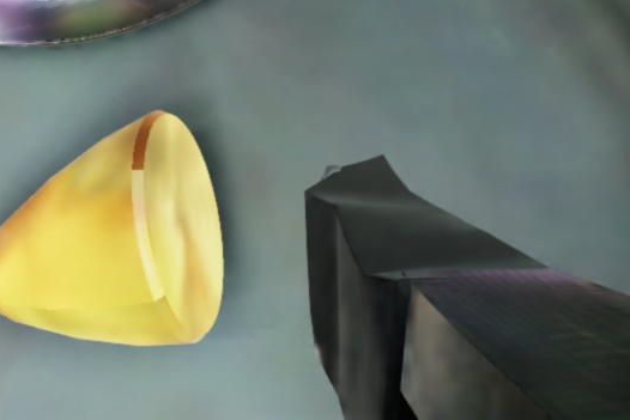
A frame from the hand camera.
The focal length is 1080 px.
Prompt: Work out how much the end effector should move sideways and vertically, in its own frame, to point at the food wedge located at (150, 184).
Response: 0.5 centimeters right and 3.2 centimeters down

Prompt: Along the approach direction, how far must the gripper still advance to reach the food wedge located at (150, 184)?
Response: approx. 5.4 centimeters

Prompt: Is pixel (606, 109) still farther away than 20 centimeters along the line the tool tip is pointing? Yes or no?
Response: no

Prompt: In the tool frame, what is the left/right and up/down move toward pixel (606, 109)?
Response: 8.6 centimeters right and 3.5 centimeters down

